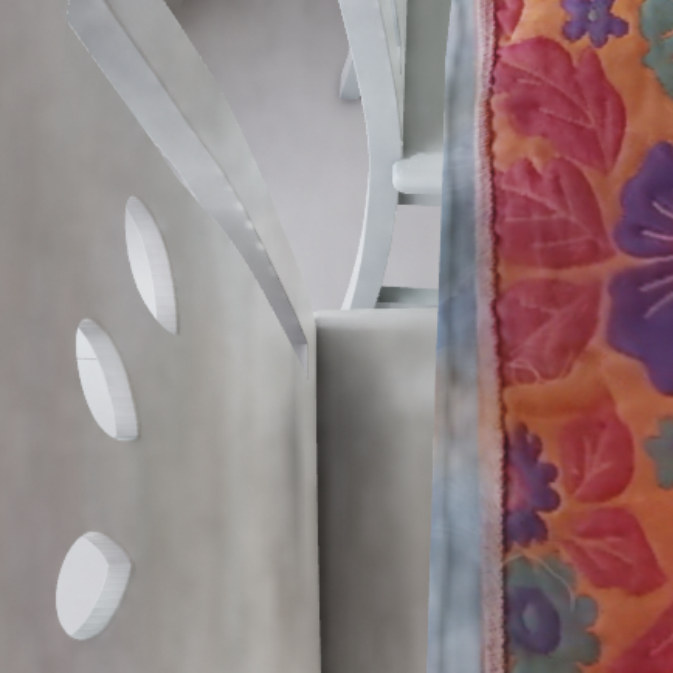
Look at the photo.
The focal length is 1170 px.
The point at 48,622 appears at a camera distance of 33.9cm.
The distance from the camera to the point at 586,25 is 49.5cm.
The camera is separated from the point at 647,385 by 43.4cm.
